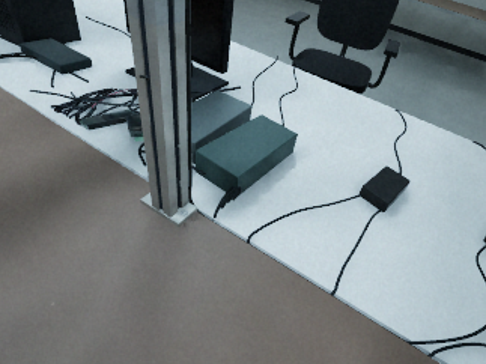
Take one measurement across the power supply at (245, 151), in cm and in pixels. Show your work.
Real size ≈ 11.1 cm
Opposite edges: (230, 132), (264, 175)
Size in the image = √((264 - 230)² + (175 - 132)²) = 55 px
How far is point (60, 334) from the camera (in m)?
0.336
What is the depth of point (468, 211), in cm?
65.9
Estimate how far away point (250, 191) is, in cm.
57.0
